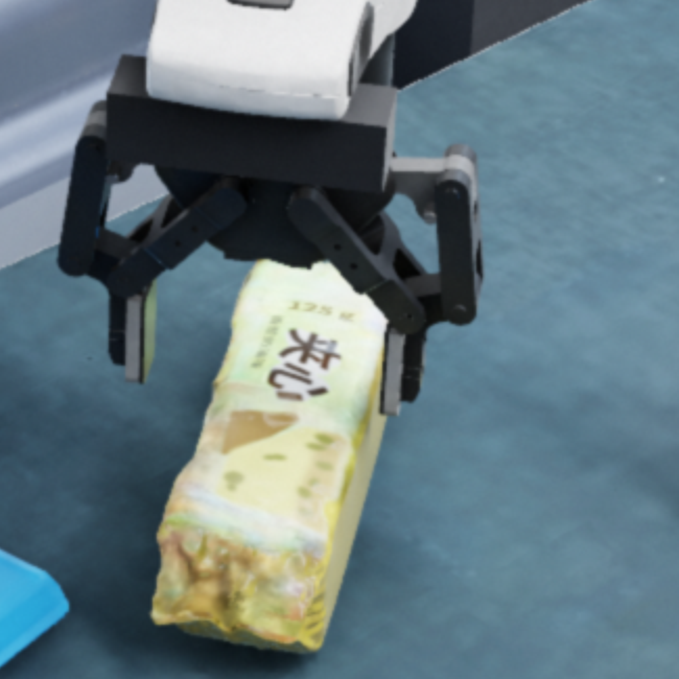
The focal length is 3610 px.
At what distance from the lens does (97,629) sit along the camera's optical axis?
1273 millimetres

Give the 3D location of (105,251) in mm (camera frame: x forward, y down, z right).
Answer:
(1269, -31, -82)

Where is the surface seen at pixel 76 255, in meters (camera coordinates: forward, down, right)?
(1.265, -0.029, -0.092)

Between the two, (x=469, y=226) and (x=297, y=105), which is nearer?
(x=297, y=105)

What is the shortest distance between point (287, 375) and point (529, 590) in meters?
0.117

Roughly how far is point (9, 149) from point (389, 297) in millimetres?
411

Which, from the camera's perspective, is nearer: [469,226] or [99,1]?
[469,226]

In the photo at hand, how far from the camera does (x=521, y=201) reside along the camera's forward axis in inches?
59.93

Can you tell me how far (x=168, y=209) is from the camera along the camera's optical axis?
1.267m

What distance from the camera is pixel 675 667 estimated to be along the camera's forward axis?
4.164ft

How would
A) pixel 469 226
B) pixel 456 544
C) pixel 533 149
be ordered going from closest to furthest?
pixel 469 226, pixel 456 544, pixel 533 149

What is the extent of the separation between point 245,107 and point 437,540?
25.1cm

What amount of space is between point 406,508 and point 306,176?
0.221m

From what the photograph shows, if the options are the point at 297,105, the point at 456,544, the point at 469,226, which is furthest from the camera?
the point at 456,544

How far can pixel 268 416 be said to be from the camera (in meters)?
1.294

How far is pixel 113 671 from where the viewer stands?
1.255 m

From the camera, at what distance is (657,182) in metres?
1.540

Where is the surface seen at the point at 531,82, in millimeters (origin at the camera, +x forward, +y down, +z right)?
(1606, -114, 86)

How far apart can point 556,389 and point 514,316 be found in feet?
0.172

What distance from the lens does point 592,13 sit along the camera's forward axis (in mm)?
1661

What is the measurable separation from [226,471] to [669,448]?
200 millimetres

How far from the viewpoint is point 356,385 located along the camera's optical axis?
1.314m

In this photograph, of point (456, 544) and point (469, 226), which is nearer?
point (469, 226)
